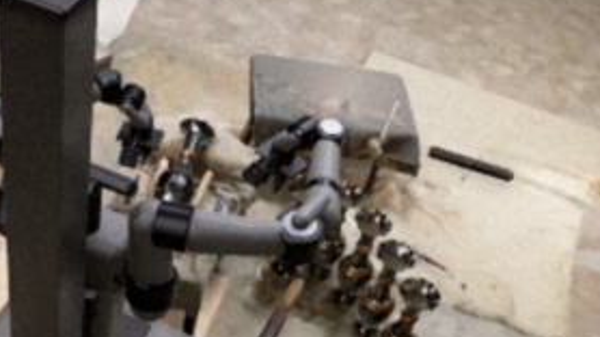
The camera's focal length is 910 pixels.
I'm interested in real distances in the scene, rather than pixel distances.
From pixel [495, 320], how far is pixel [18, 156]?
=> 161 centimetres
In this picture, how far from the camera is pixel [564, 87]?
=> 349 centimetres
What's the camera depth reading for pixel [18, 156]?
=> 133 centimetres
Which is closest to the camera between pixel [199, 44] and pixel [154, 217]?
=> Pixel [154, 217]
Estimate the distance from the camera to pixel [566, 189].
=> 304 centimetres
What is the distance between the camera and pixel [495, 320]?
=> 255 centimetres
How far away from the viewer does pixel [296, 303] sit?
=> 245 centimetres
